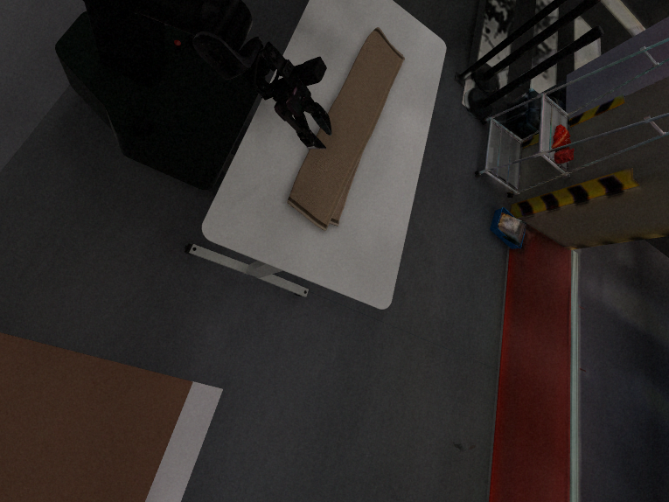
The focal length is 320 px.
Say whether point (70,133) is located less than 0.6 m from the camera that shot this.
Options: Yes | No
No
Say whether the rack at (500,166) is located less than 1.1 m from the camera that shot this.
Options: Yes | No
No
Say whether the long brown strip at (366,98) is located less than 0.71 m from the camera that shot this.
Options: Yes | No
No
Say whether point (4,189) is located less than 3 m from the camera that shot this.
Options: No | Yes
Yes
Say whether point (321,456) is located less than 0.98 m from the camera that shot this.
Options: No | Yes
No
